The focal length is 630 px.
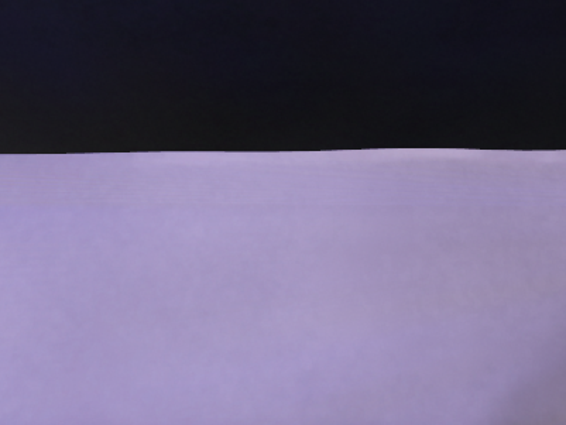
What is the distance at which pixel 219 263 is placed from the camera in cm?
23.7

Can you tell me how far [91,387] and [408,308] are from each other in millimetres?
116

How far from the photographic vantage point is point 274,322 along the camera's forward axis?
0.745 feet

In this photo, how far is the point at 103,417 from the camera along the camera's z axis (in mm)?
216

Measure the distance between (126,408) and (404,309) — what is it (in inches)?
4.07

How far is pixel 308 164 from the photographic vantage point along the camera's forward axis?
253mm

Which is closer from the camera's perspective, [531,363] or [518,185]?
[531,363]

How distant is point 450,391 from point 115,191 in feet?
0.484

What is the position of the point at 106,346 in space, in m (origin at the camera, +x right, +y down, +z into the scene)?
(-0.063, 0.048, 0.226)

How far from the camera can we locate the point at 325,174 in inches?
9.87

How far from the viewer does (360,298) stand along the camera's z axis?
0.752 feet

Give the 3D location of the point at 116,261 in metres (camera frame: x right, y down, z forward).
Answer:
(-0.063, 0.019, 0.239)

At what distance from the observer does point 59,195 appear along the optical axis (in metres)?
0.252

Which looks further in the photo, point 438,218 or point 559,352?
point 438,218

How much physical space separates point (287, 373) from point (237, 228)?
0.192 ft

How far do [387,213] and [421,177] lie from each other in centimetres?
2.1

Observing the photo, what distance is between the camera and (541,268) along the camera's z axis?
231mm

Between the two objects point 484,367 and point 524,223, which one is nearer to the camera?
point 484,367

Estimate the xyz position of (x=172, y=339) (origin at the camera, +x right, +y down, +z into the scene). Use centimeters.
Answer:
(-3.9, 4.6, 22.6)

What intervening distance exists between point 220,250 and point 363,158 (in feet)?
0.223

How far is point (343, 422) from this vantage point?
21.2cm
